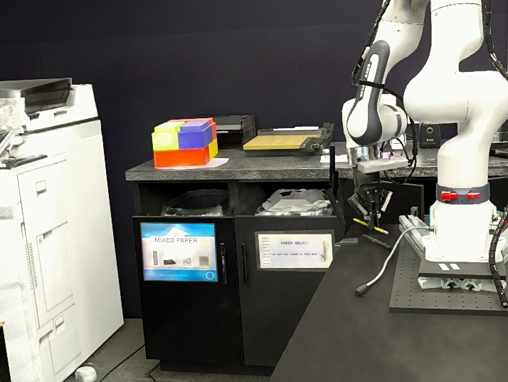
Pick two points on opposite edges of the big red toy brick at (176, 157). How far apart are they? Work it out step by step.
Physical size ≈ 20.8 cm
Endpoints: (154, 160), (209, 154)
Size in pixels = sqrt((209 - 154)^2 + (160 - 154)^2) = 55 px
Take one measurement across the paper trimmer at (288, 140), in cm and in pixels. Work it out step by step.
Physical size ≈ 34.2 cm
Endpoints: (249, 141), (331, 139)
Size in pixels = sqrt((331 - 249)^2 + (141 - 139)^2) = 82 px
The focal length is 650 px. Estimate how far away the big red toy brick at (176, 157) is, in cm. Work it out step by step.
Distance = focal length * physical size / size in pixels = 650 * 20.8 / 55 = 245.8 cm
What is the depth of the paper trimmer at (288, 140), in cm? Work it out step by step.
Distance = focal length * physical size / size in pixels = 650 * 34.2 / 82 = 271.1 cm
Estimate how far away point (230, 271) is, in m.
2.445
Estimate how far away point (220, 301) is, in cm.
247.9
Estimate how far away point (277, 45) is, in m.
2.829
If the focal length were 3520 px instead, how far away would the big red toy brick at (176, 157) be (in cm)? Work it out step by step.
Distance = focal length * physical size / size in pixels = 3520 * 20.8 / 55 = 1331.2 cm
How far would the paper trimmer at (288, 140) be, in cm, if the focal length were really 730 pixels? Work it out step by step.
Distance = focal length * physical size / size in pixels = 730 * 34.2 / 82 = 304.5 cm
